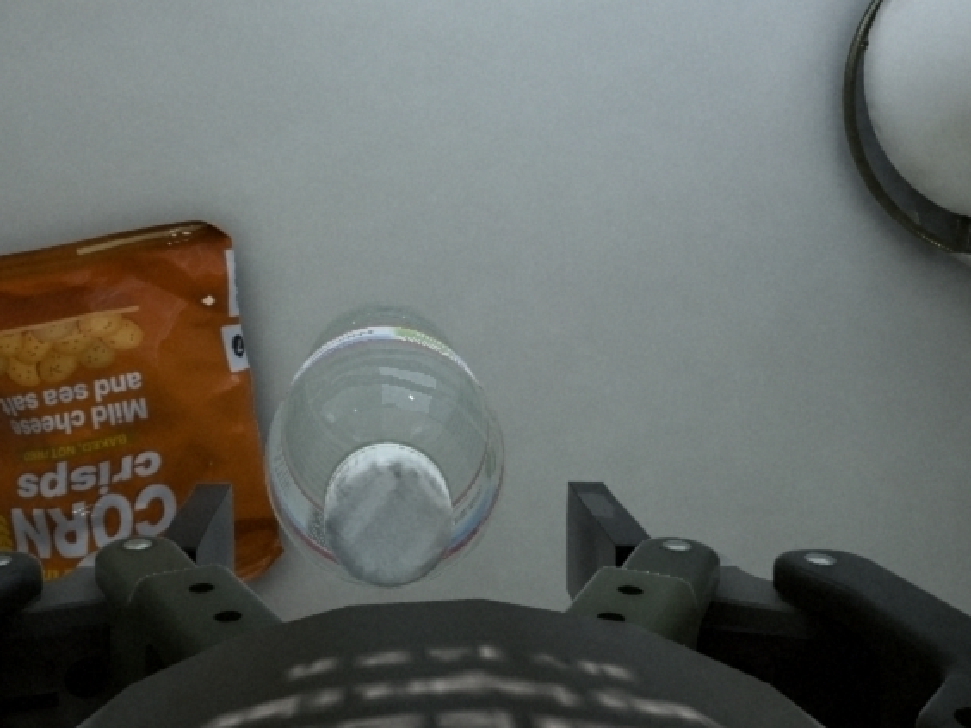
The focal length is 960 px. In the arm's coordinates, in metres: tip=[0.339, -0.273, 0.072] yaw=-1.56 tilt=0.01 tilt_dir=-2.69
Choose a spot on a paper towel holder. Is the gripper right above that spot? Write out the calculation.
Paper towel holder: pixel (866, 171)
Going straight down, the gripper lands at: (399, 511)
Error right in the picture ≈ 0.189 m
Error up in the picture ≈ 0.081 m
Picture right, in the arm's axes = (cos(yaw), sin(yaw)) = (cos(-1.56), sin(-1.56)) = (0.011, -1.000)
Picture up, in the arm's axes = (-sin(yaw), cos(yaw)) = (1.000, 0.011)
Move = error right · picture right + error up · picture up = 0.189 · (0.011, -1.000) + 0.081 · (1.000, 0.011) = (0.083, -0.188) m
New position = tip + move = (0.339, -0.273) + (0.083, -0.188) = (0.422, -0.461) m
Length of the move = √(0.083² + (-0.188)²) = 0.206 m
Lined up (within 0.02 m)? 0.206 ≥ 0.02, so no
